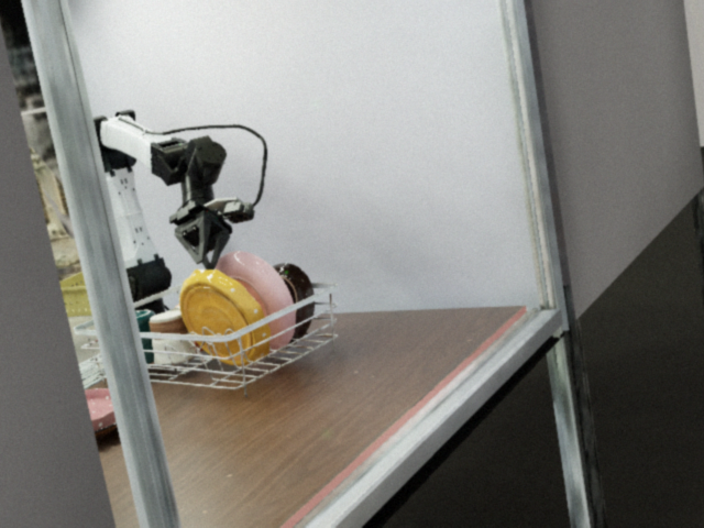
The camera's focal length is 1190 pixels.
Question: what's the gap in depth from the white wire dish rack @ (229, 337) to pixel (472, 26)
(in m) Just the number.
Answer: 0.29

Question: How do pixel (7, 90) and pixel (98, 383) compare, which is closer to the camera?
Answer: pixel (7, 90)

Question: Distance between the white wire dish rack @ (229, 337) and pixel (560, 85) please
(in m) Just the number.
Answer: 0.85

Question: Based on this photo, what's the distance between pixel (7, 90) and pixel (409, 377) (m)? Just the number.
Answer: 1.04

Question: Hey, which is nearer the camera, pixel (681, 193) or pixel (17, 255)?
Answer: pixel (17, 255)

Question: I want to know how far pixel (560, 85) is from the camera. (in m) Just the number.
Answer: 2.30

